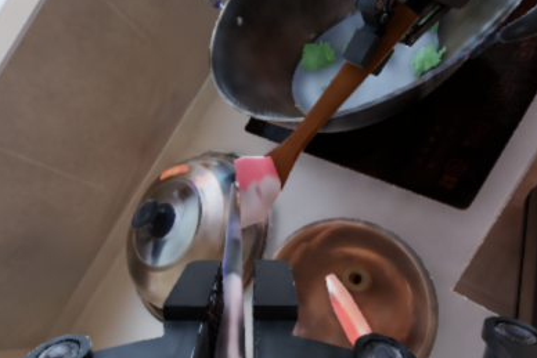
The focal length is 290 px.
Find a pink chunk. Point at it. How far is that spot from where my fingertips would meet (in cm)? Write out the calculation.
Where the fingertips would meet: at (239, 292), depth ≈ 6.8 cm
Pink chunk: at (265, 180), depth ≈ 24.0 cm
Ahead = object depth - fingertip depth = 24.0 - 6.8 = 17.2 cm
Right of the fingertips ≈ 0.8 cm
Down from the fingertips ≈ -4.7 cm
Straight-line distance = sqrt(ahead^2 + right^2 + down^2) = sqrt(17.2^2 + 0.8^2 + (-4.7)^2) = 17.8 cm
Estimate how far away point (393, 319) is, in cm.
34.8
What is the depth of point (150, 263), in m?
0.49
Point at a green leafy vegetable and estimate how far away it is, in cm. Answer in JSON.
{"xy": [319, 57], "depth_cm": 45.6}
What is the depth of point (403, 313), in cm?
34.0
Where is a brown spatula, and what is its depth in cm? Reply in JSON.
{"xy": [339, 91], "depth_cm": 19.9}
